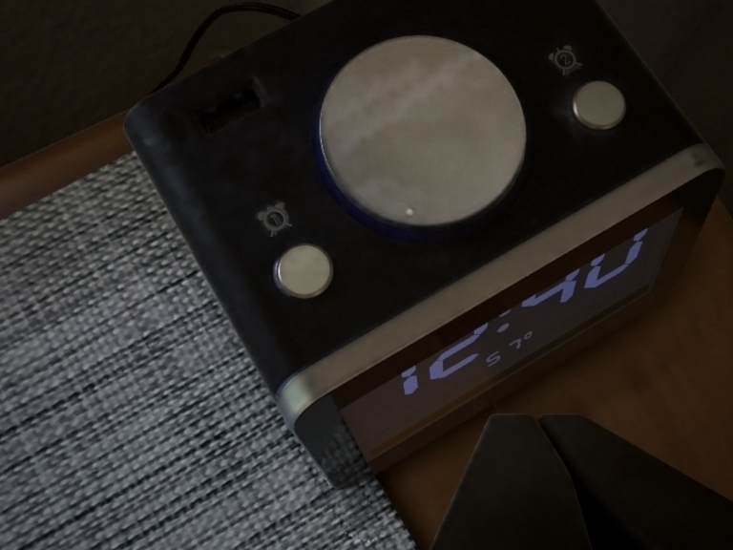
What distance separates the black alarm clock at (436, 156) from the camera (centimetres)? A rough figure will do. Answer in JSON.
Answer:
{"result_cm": 15}
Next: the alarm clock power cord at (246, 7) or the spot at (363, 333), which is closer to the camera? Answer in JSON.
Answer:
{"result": "spot at (363, 333)"}
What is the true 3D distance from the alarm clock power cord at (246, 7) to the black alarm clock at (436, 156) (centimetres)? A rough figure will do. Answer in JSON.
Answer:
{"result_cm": 11}
